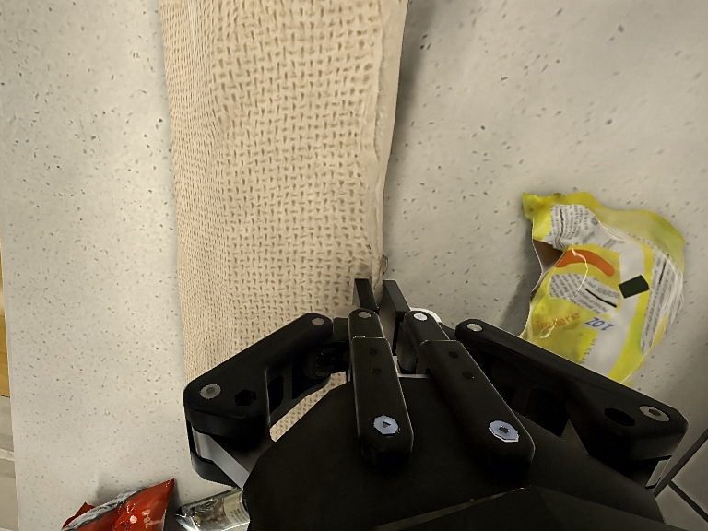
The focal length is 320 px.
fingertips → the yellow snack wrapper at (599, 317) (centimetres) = 14
